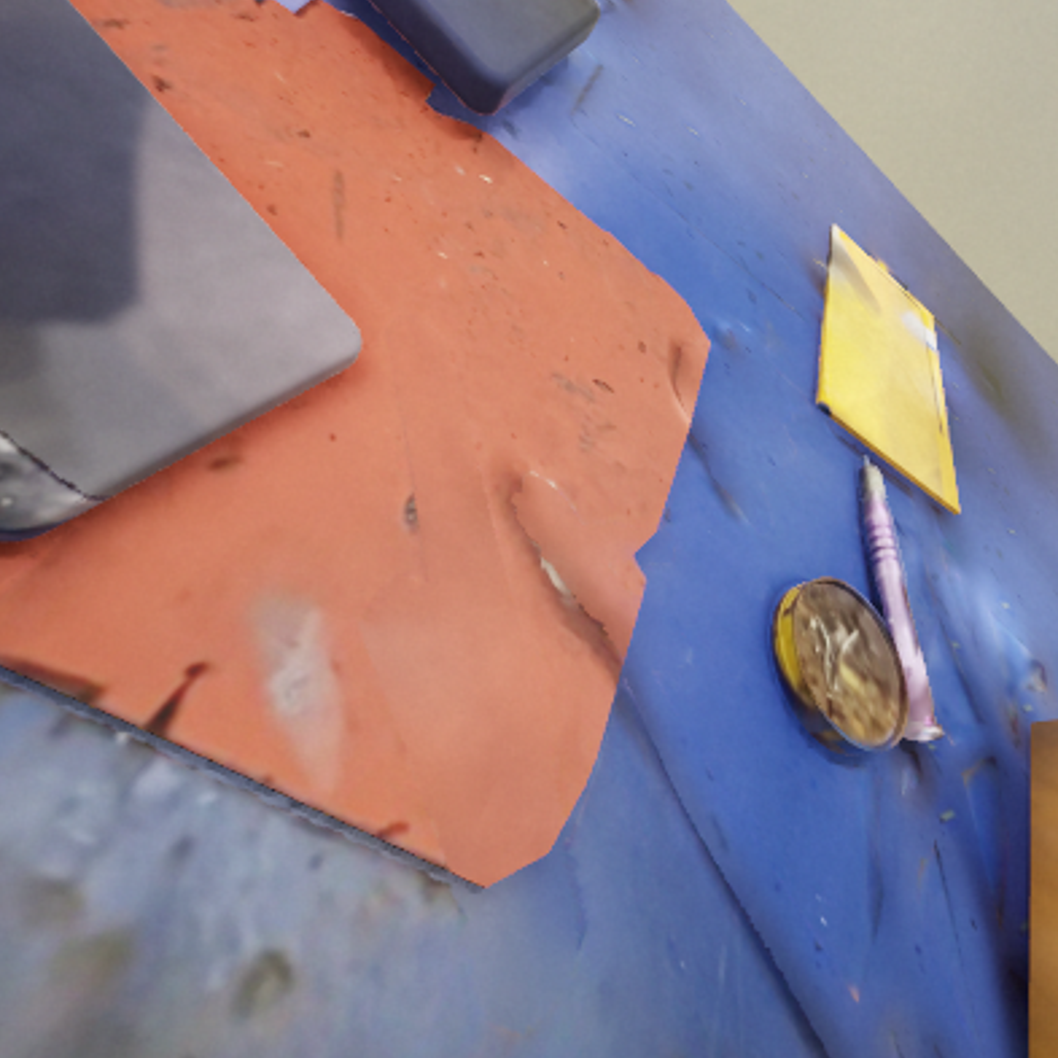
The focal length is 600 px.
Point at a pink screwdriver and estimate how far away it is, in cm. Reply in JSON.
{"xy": [887, 539], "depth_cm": 22.8}
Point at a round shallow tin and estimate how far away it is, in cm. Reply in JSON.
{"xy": [819, 682], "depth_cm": 17.5}
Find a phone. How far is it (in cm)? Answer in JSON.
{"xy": [510, 30], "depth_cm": 20.1}
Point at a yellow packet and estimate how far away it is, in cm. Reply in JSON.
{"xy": [865, 367], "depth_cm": 30.0}
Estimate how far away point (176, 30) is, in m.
0.15
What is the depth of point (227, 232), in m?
0.13
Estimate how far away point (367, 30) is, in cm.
19.5
